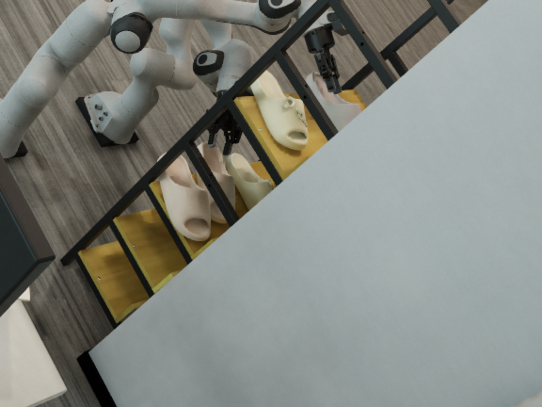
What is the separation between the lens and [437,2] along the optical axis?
65.43 inches

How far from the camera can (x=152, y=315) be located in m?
2.096

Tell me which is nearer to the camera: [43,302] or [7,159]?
[43,302]

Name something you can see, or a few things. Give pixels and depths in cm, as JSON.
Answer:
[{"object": "beige slipper", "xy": [195, 207], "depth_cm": 214.7}, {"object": "cream slipper", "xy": [278, 113], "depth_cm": 198.8}]

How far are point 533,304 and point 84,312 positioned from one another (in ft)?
4.533

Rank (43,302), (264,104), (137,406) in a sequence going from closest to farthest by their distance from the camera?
(264,104) → (137,406) → (43,302)

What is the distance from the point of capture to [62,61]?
2.327 metres

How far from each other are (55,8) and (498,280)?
2239 mm

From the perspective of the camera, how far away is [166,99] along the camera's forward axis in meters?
3.282

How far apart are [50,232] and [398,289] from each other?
4.130ft

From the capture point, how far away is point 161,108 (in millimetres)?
3225

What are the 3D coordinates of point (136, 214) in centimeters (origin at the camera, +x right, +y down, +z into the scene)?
(-39.0, 3.1, 235.3)

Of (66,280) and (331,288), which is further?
(66,280)

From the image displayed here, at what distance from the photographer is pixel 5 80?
273.8 centimetres

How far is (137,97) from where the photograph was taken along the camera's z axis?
276.7 centimetres

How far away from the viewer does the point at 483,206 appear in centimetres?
153.2

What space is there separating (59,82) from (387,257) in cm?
115.0

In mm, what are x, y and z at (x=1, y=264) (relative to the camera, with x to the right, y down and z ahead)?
(-276, 62, 825)
